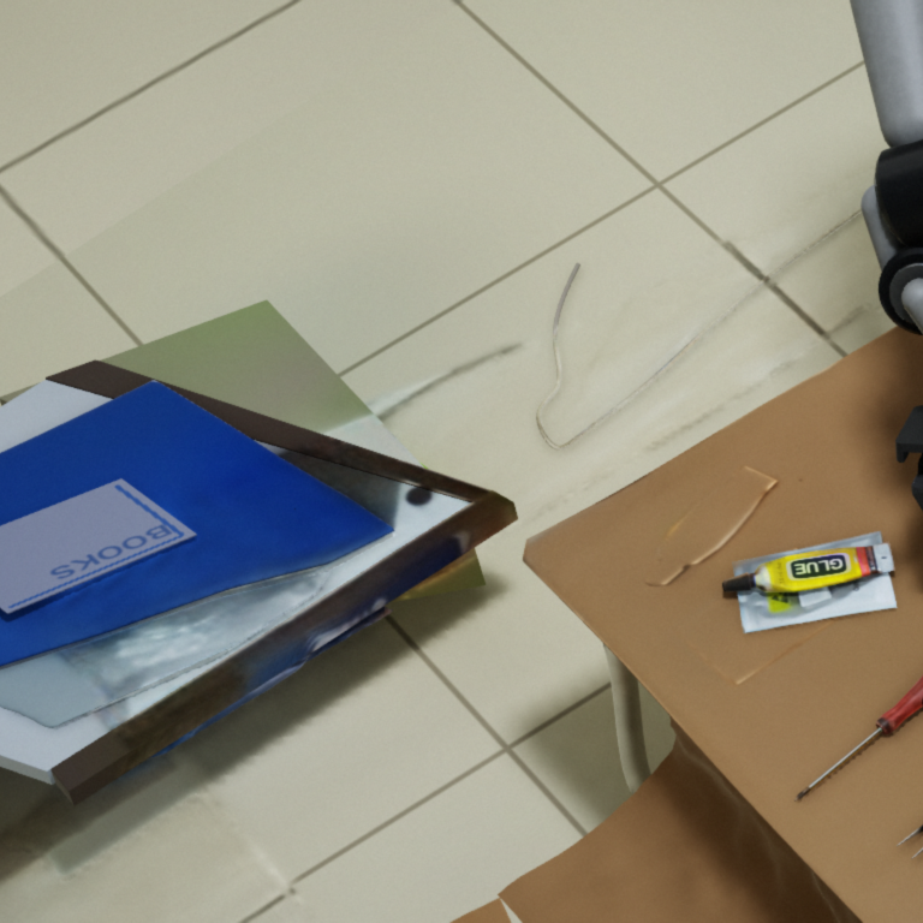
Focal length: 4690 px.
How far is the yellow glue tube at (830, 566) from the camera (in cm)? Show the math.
Physical size ~ 9.4 cm
Edges: (750, 580), (892, 556)
Size in the image = sqrt((892 - 750)**2 + (580 - 556)**2) = 144 px
Depth = focal length * physical size / size in the image = 4690 * 9.4 / 144 = 306.2 cm
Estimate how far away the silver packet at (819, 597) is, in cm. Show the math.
Physical size ~ 10.0 cm
Edges: (740, 611), (892, 586)
Size in the image = sqrt((892 - 740)**2 + (611 - 586)**2) = 154 px
Depth = focal length * physical size / size in the image = 4690 * 10.0 / 154 = 304.5 cm
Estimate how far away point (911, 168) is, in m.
2.86
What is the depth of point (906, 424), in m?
2.95
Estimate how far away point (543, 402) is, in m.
3.57
